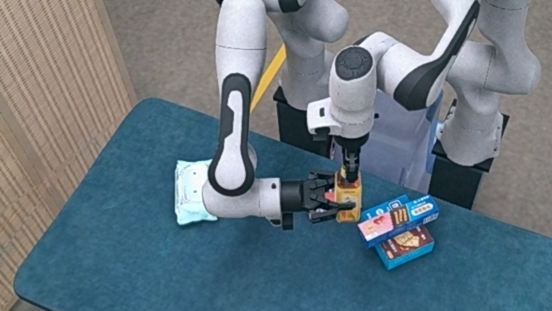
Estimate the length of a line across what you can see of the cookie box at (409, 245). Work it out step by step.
True span ≈ 14.1 cm
Opposite edges: (381, 258), (430, 236)
Apparent span = sqrt((430 - 381)^2 + (258 - 236)^2) = 54 px
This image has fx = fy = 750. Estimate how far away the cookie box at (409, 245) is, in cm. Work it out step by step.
Distance = focal length * true span / apparent span = 750 * 14.1 / 54 = 195.8 cm
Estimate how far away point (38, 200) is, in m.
2.608
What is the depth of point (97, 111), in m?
2.704
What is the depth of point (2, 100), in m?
2.231
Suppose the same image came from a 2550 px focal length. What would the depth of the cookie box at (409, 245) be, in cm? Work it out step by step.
Distance = focal length * true span / apparent span = 2550 * 14.1 / 54 = 665.8 cm
